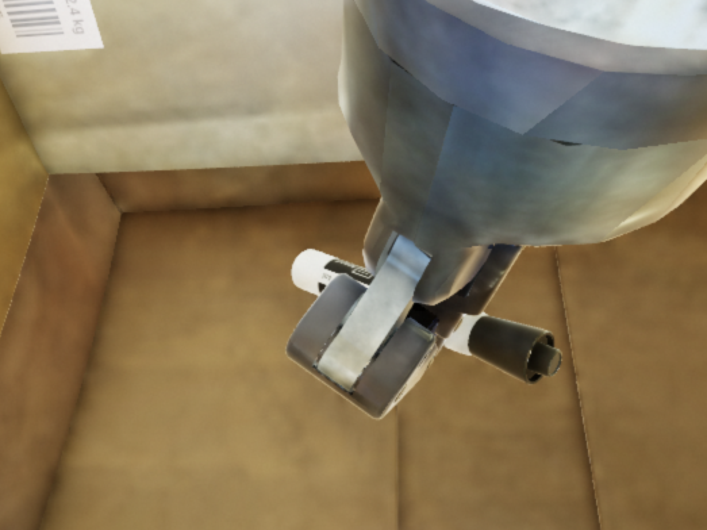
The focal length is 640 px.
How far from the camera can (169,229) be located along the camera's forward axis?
1.370 ft

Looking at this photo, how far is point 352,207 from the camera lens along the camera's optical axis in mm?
407

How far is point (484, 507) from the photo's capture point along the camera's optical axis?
300mm

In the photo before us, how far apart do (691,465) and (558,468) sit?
2.14 inches

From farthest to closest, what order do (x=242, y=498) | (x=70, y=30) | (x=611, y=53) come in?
(x=242, y=498) > (x=70, y=30) > (x=611, y=53)

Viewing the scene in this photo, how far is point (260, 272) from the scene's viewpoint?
1.271 ft

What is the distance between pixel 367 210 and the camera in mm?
405

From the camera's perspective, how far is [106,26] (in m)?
0.28

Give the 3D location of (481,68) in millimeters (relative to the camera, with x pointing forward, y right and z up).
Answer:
(86, 16, 25)

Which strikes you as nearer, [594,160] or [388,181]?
[594,160]

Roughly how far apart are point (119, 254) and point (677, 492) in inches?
13.13

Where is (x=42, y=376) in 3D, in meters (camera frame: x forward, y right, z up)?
(0.318, -0.161, -0.058)

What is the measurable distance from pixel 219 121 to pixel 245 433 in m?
0.16

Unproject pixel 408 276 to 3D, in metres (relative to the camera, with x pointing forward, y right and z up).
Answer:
(0.139, 0.012, -0.002)

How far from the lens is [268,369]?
0.35 metres

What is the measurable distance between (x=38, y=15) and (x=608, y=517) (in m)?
0.33

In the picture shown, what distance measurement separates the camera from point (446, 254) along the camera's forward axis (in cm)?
12.7

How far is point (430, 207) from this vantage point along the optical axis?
0.384 feet

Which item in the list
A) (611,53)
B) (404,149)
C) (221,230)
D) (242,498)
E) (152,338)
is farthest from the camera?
(221,230)

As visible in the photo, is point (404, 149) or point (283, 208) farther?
point (283, 208)

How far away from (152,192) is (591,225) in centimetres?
34.9

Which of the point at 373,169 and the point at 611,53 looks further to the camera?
the point at 373,169

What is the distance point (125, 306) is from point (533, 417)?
0.24 m
